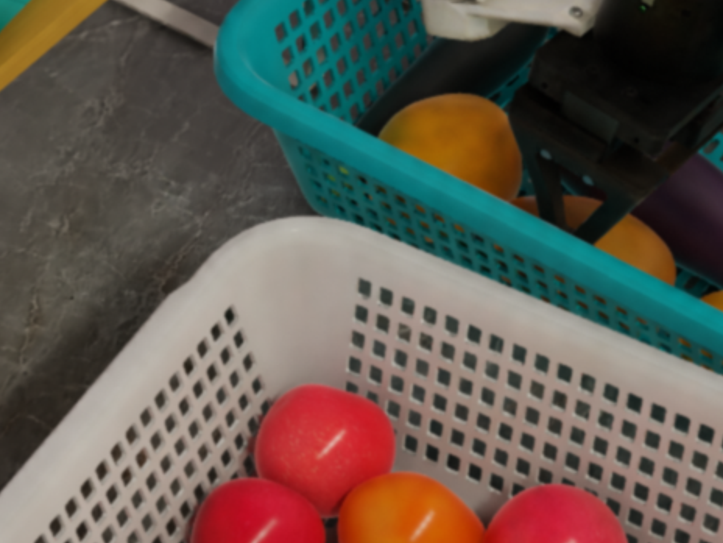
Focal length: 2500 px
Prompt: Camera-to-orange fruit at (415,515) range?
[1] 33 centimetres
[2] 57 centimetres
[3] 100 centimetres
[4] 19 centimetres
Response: 3

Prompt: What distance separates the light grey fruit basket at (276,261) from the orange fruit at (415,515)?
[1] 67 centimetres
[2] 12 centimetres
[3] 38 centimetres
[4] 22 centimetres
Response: 2

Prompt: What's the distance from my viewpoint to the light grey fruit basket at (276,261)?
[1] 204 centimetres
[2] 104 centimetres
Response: 2

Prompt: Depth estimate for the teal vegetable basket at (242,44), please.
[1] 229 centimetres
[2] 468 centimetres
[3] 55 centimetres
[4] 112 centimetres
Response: 4

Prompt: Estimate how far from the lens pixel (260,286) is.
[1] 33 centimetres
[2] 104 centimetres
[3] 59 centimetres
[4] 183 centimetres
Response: 2

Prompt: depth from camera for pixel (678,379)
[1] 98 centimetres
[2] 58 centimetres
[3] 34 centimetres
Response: 1

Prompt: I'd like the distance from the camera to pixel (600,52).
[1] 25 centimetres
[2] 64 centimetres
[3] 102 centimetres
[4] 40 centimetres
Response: 3

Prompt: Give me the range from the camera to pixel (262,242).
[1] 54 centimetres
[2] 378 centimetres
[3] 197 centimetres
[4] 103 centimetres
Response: 4

